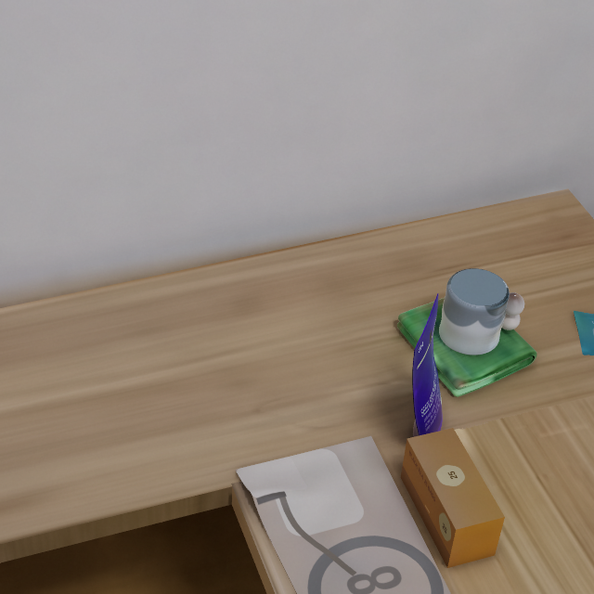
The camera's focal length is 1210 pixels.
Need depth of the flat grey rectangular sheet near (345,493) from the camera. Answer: About 1.60 m.
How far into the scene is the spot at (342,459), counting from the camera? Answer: Around 1.64 m.
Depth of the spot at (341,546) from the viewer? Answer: Its depth is about 1.54 m.
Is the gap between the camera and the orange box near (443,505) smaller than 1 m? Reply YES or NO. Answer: NO
